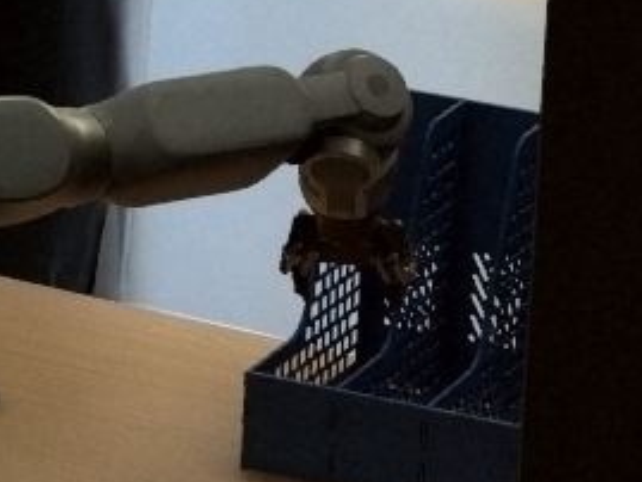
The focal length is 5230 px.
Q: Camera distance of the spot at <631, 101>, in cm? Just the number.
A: 246
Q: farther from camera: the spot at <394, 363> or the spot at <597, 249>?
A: spot at <394, 363>
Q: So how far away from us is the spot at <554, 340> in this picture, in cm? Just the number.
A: 251
